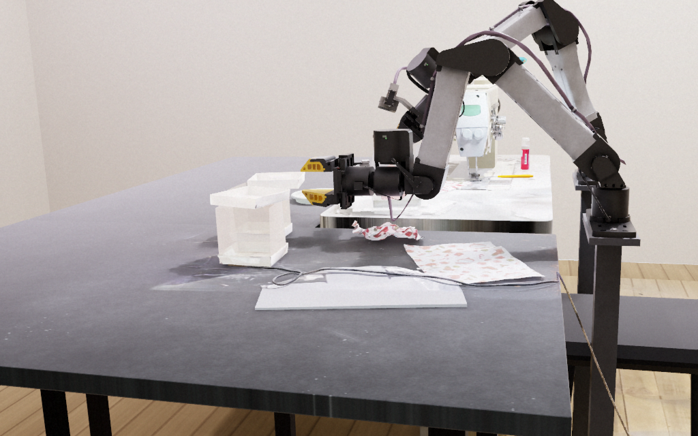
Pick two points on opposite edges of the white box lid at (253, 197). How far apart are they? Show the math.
Physical size ≈ 13.6 cm
Edges: (209, 197), (288, 197)
Apparent size = 288 − 209 = 79 px
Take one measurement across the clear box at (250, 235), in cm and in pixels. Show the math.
Physical size ≈ 8.4 cm
Edges: (249, 208), (252, 256)
Apparent size = √((252 − 249)² + (256 − 208)²) = 48 px
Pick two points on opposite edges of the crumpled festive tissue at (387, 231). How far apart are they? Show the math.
Physical size ≈ 12.6 cm
Edges: (353, 230), (417, 232)
Apparent size = √((417 − 353)² + (232 − 230)²) = 64 px
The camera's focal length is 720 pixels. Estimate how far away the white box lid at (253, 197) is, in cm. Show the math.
Distance = focal length × physical size ÷ apparent size = 720 × 13.6 ÷ 79 = 123.9 cm
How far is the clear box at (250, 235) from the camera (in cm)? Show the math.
Distance = focal length × physical size ÷ apparent size = 720 × 8.4 ÷ 48 = 126.0 cm
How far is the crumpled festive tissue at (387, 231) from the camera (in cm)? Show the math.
Distance = focal length × physical size ÷ apparent size = 720 × 12.6 ÷ 64 = 141.8 cm
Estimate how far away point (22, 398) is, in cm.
235.3
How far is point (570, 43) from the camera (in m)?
1.654
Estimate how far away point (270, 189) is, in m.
1.297
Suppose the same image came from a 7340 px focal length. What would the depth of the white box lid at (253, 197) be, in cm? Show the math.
Distance = focal length × physical size ÷ apparent size = 7340 × 13.6 ÷ 79 = 1263.6 cm
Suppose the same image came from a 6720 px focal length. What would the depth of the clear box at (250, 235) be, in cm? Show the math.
Distance = focal length × physical size ÷ apparent size = 6720 × 8.4 ÷ 48 = 1176.0 cm
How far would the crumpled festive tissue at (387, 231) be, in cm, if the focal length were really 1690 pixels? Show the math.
Distance = focal length × physical size ÷ apparent size = 1690 × 12.6 ÷ 64 = 332.7 cm
